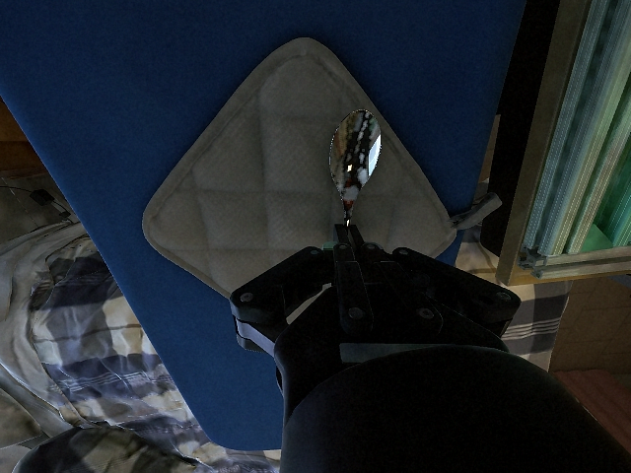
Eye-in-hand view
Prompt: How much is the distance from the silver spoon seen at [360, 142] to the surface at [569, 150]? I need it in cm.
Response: Approximately 27.0 cm.

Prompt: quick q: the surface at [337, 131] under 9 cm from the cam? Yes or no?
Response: No.

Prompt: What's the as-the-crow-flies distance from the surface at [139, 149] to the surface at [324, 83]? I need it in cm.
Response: Approximately 14.5 cm.

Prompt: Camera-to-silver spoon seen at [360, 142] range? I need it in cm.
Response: Approximately 13.9 cm.

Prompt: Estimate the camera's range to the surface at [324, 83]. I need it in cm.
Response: Approximately 13.6 cm.

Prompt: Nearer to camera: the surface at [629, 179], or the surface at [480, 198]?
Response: The surface at [629, 179].

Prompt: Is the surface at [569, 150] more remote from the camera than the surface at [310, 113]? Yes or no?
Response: Yes.

